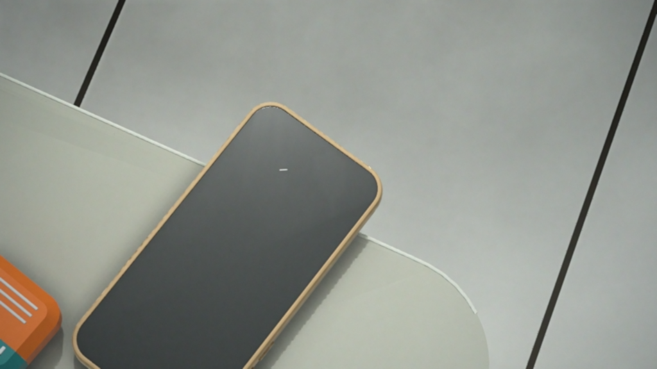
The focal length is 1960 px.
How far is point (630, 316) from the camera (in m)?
1.675
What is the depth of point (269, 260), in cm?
89.8
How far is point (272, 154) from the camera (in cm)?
91.2
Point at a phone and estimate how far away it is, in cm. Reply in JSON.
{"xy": [288, 233], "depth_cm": 90.1}
